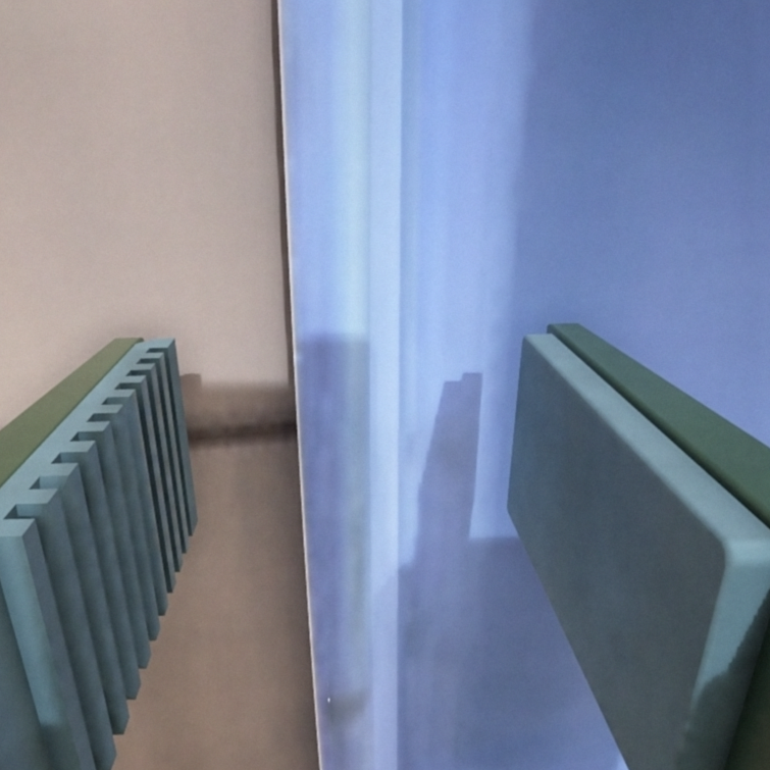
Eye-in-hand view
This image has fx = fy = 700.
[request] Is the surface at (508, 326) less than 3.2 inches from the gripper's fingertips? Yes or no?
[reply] Yes
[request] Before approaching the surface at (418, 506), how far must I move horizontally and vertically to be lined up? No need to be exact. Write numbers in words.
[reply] One inch to the right and one inch down
